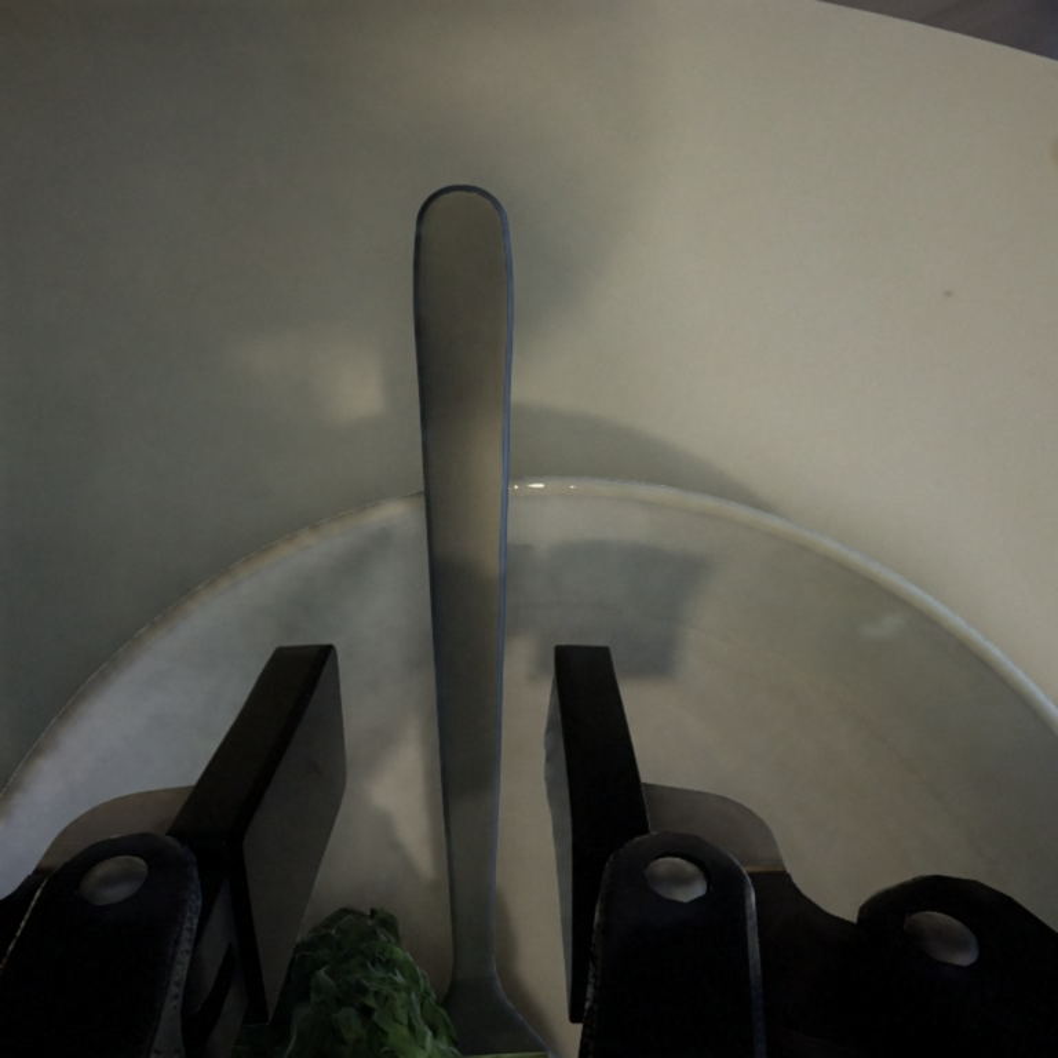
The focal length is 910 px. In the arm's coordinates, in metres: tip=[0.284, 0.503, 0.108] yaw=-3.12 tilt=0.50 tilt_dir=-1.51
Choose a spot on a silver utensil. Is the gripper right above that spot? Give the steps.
Silver utensil: at (464, 371)
Where the gripper would land: (458, 703)
Gap right in the picture ≈ 0.001 m
Gap up in the picture ≈ 0.046 m
Picture right, in the arm's axes = (cos(yaw), sin(yaw)) = (cos(-3.12), sin(-3.12)) = (-1.000, -0.022)
Picture up, in the arm's axes = (-sin(yaw), cos(yaw)) = (0.022, -1.000)
Move = gap right · picture right + gap up · picture up = 0.001 · (-1.000, -0.022) + 0.046 · (0.022, -1.000) = (0.000, -0.046) m
New position = tip + move = (0.284, 0.503) + (0.000, -0.046) = (0.284, 0.457) m
Distance to move = √(0.000² + (-0.046)²) = 0.046 m
Lined up (within 0.02 m)? 0.046 ≥ 0.02, so no
